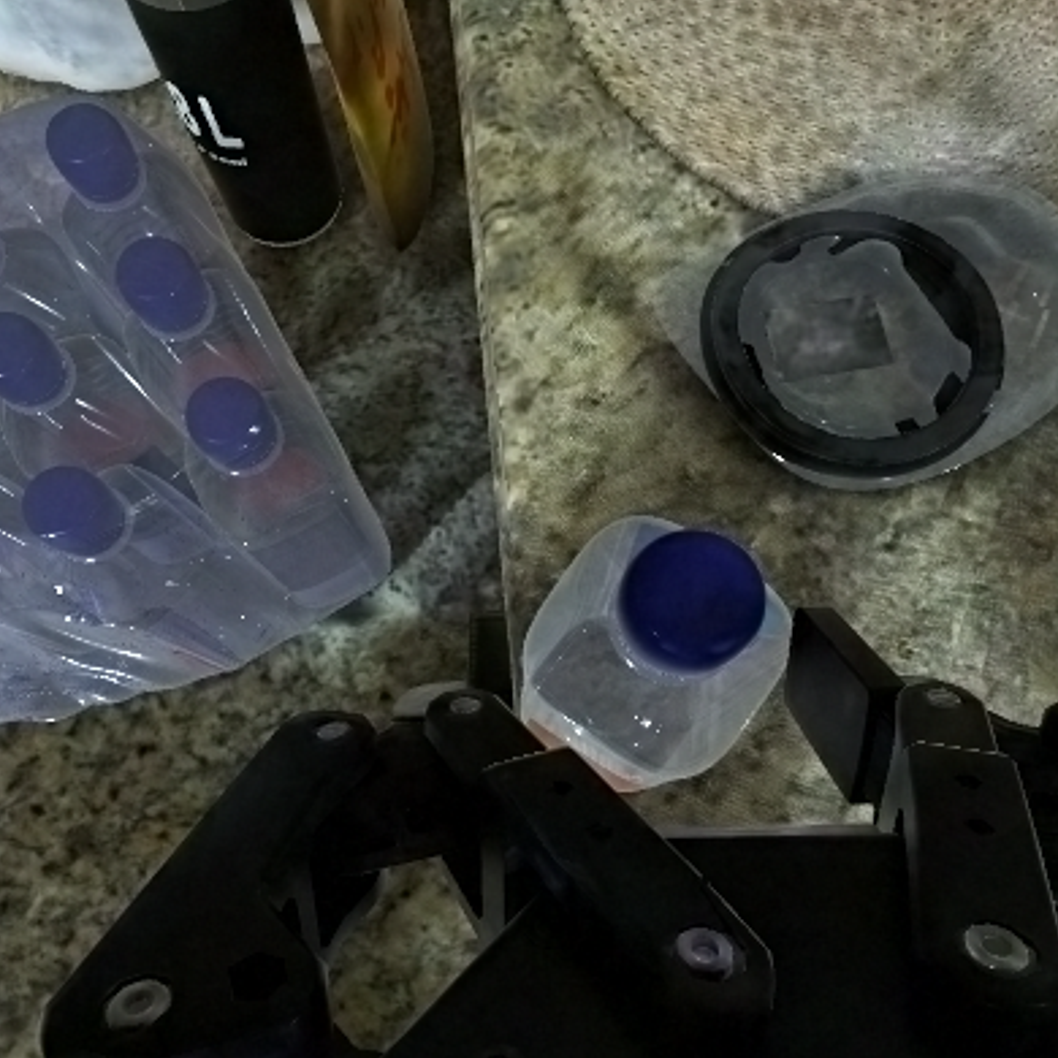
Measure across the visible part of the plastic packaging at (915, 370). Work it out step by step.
Actual size ≈ 13.3 cm
Edge pixels: (834, 195), (959, 466)
Size in the image = √((959 - 834)² + (466 - 195)²) = 298 px
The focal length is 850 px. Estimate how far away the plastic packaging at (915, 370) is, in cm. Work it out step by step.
Distance = focal length · actual size / size in the image = 850 · 13.3 / 298 = 37.9 cm
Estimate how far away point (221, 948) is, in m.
0.079
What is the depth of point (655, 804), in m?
0.343
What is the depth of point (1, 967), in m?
0.446
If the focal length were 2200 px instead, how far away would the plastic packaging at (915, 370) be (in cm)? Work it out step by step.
Distance = focal length · actual size / size in the image = 2200 · 13.3 / 298 = 98.2 cm
